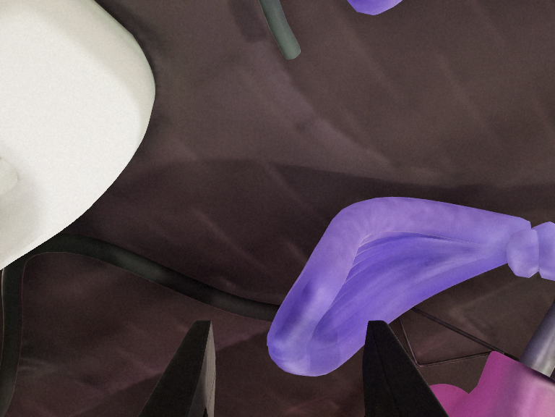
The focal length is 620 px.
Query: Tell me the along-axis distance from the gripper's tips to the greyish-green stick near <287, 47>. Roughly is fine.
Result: The greyish-green stick near <287, 47> is 0.02 m ahead.
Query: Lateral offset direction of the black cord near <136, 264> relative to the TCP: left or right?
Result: Easy: left.
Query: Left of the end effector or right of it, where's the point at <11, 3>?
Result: Confirmed: left.
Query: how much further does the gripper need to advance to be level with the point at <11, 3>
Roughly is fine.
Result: The point at <11, 3>: 0.01 m.
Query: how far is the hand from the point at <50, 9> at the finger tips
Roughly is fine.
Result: About 0.07 m straight-line.
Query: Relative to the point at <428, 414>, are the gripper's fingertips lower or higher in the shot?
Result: In the shot, the gripper's fingertips appear higher than the point at <428, 414>.
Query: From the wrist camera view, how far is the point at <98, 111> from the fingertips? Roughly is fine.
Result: 0.06 m away.
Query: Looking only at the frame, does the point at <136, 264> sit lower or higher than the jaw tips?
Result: The point at <136, 264> is higher in the frame.
